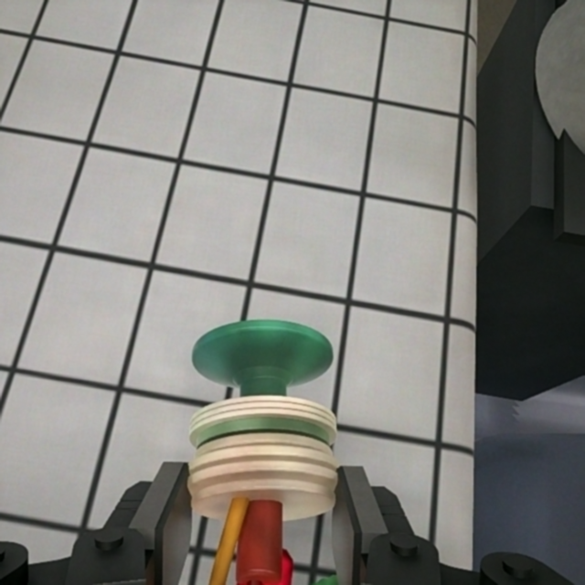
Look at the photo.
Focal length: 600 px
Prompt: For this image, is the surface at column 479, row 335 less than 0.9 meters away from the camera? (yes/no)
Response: yes

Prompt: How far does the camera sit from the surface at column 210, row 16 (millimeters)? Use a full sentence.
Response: Measured from the camera, the surface at column 210, row 16 is 276 millimeters away.

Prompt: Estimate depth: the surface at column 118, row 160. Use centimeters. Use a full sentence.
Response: The range from the camera to the surface at column 118, row 160 is 24.6 centimeters.

